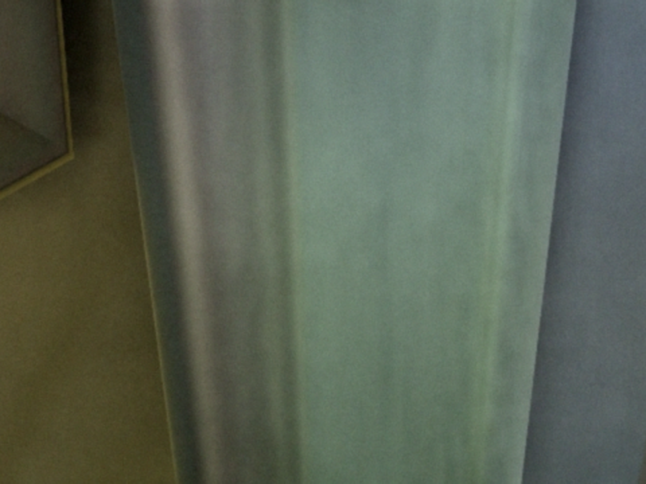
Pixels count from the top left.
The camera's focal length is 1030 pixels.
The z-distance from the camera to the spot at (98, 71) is 110 millimeters.
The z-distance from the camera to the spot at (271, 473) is 72 millimeters.
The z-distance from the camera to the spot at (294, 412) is 70 millimeters.
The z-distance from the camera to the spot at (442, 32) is 61 millimeters.
